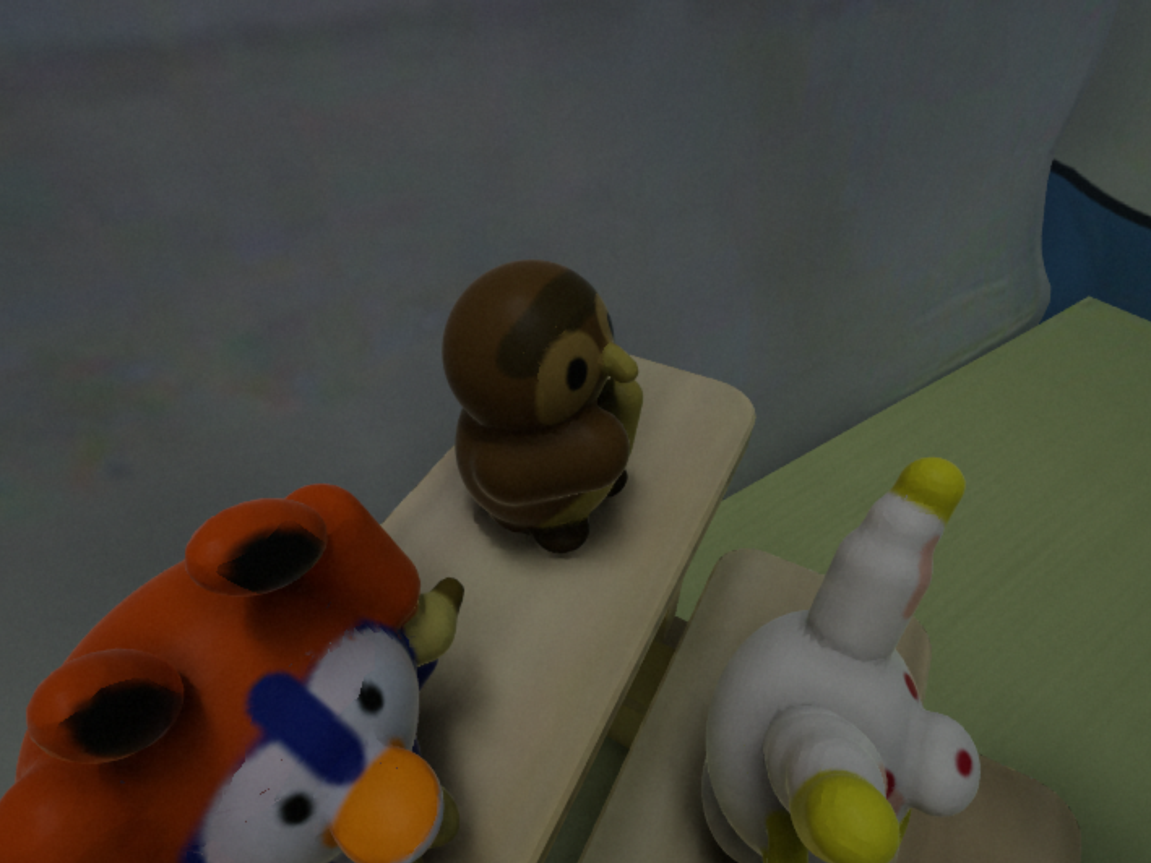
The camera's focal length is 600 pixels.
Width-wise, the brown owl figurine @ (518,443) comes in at 2.9 cm.
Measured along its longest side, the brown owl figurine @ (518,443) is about 4.7 cm.
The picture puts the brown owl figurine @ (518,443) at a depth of 8.6 cm.
